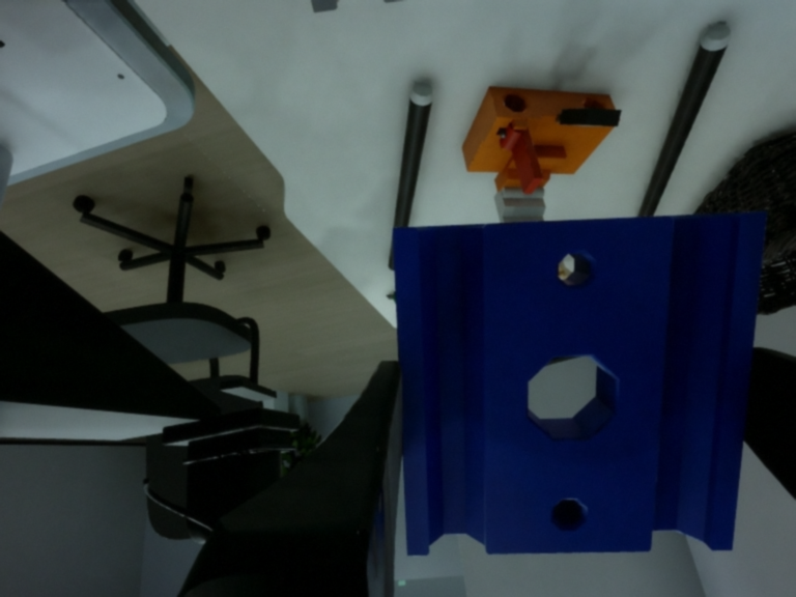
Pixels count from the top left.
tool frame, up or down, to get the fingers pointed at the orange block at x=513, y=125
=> up
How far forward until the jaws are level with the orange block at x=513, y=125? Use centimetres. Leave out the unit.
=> 19.4
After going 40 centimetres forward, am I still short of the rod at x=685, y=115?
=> no
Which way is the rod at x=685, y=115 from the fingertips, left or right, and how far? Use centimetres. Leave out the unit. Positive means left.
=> -16.2
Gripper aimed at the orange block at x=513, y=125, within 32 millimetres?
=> no
